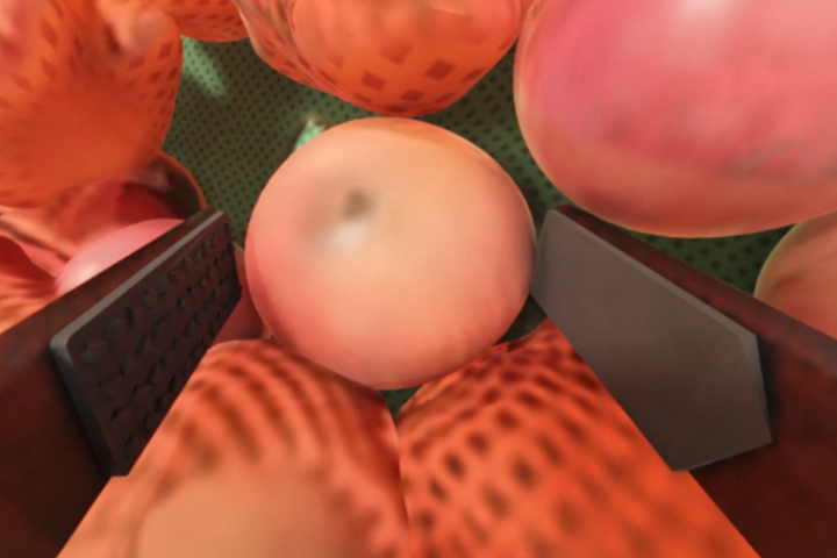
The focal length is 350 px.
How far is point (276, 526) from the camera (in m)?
0.060
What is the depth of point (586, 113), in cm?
6.3
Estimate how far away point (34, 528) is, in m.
0.039
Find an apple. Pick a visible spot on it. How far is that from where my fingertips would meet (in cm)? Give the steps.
Where the fingertips would meet: pixel (386, 254), depth ≈ 9.1 cm
Apple: pixel (415, 240), depth ≈ 7.4 cm
Ahead = object depth - fingertip depth = 7.4 - 9.1 = -1.7 cm
Right of the fingertips ≈ 0.5 cm
Down from the fingertips ≈ -0.4 cm
Straight-line distance = sqrt(ahead^2 + right^2 + down^2) = sqrt((-1.7)^2 + 0.5^2 + (-0.4)^2) = 1.8 cm
